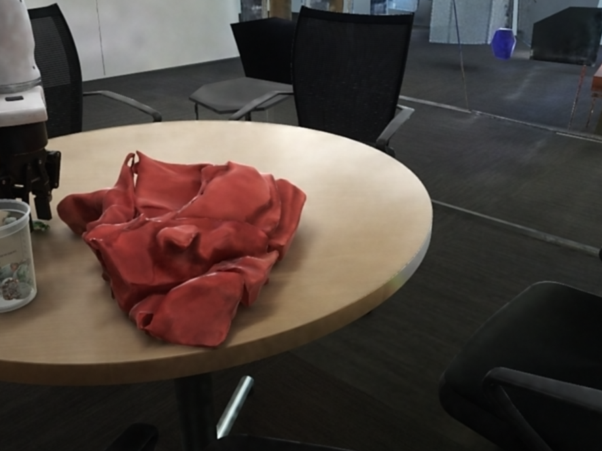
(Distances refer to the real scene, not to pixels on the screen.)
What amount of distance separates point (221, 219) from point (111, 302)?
0.172 metres

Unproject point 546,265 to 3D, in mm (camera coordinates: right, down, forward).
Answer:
(972, 160, 2302)

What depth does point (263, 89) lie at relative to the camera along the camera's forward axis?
8.475 feet

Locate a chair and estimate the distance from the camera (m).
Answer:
[359, 88], 2.116 m

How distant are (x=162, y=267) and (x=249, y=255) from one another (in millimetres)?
110

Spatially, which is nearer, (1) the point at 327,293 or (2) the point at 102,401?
(1) the point at 327,293

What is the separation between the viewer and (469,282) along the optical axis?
2200mm

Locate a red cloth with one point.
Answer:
[178, 249]

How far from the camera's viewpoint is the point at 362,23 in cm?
207.9

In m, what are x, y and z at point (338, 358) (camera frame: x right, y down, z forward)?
(0.116, 0.401, 1.815)

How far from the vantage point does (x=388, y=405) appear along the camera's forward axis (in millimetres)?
1626

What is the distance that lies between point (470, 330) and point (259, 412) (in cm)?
74.8

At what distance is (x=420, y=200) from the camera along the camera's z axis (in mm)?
1031

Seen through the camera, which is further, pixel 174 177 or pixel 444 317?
pixel 444 317

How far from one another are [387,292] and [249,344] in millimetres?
215

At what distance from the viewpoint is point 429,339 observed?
1887 mm

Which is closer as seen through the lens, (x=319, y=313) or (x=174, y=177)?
(x=319, y=313)

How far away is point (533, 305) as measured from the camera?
1.192 meters

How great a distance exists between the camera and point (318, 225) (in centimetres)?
95.0
